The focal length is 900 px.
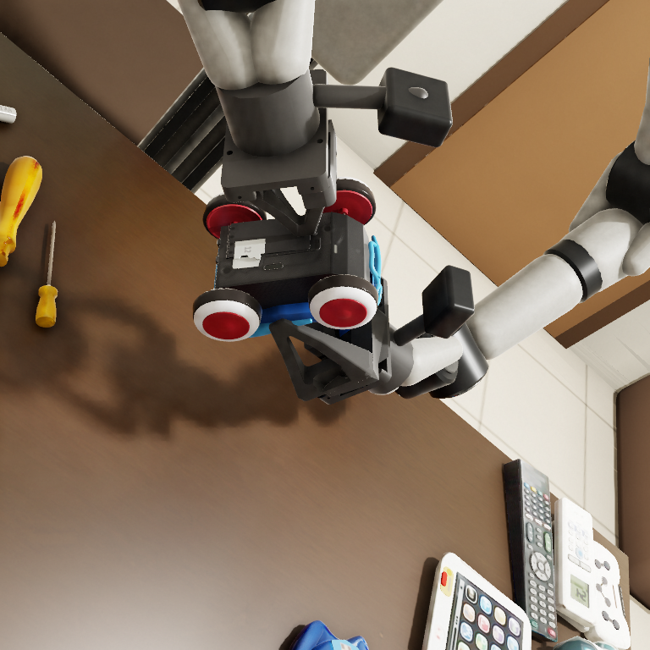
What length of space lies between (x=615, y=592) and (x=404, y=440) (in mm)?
331

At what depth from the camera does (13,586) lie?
0.622 metres

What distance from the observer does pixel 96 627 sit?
64.7 cm

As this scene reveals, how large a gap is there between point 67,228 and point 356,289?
1.116 ft

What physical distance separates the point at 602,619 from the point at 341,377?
0.537 metres

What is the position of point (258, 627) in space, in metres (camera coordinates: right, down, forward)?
(-0.054, 0.247, 0.737)

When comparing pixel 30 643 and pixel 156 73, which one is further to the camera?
pixel 156 73

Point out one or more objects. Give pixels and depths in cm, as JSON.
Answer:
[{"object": "black toy car", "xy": [250, 242], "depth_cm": 65.6}, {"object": "white air conditioner remote", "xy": [570, 521], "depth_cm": 105.6}, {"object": "large yellow screwdriver", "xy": [12, 209], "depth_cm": 75.8}, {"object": "small yellow screwdriver", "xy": [45, 301], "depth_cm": 74.3}, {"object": "black tv remote", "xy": [529, 548], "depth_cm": 100.4}]

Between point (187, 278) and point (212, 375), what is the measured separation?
4.20 inches

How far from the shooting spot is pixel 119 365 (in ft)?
2.558

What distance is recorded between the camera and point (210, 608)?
2.351 feet

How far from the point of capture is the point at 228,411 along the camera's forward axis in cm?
83.6

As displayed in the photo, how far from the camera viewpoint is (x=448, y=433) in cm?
104.4

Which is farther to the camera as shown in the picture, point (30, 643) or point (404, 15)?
point (404, 15)

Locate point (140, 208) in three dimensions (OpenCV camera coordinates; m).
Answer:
(-0.183, -0.115, 0.895)

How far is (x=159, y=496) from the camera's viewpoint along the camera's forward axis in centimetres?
73.8

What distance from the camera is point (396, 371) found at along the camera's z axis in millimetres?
742

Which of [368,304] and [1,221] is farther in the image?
[1,221]
